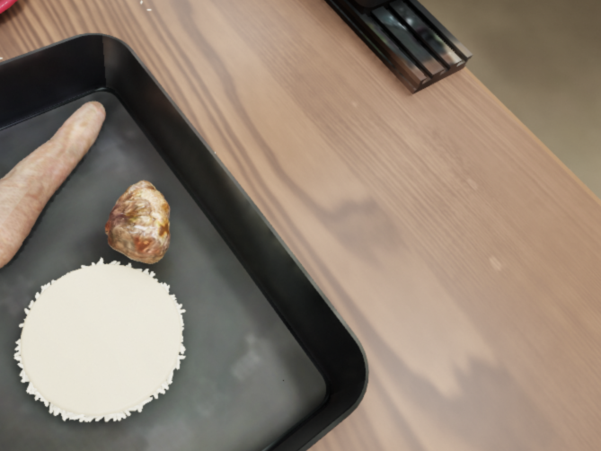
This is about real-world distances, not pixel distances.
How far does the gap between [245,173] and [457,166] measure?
0.156 m

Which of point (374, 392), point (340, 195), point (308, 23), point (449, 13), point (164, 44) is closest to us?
point (374, 392)

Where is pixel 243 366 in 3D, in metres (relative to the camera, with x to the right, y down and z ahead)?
(-0.031, 0.077, 0.307)

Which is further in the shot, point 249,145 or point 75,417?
point 249,145

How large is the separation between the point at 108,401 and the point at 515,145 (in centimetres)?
34.0

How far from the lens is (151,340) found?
293 millimetres

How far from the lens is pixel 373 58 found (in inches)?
17.78

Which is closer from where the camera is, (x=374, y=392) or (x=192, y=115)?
(x=374, y=392)

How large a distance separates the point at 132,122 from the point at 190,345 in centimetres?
15.6

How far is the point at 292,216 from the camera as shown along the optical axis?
36.5 centimetres

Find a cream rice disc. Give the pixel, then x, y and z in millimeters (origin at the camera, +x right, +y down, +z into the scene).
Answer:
(101,331), at (-105, 56, 289)

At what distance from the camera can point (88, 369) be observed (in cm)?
27.8

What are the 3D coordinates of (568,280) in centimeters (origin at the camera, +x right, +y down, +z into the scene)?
(17.5, 3.6, 39.2)

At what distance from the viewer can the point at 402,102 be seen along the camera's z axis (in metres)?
0.436

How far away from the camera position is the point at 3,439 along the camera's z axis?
0.262m

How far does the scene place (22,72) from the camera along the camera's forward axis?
1.064 feet

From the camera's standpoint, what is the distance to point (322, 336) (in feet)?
0.998

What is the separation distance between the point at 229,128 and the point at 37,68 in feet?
0.425
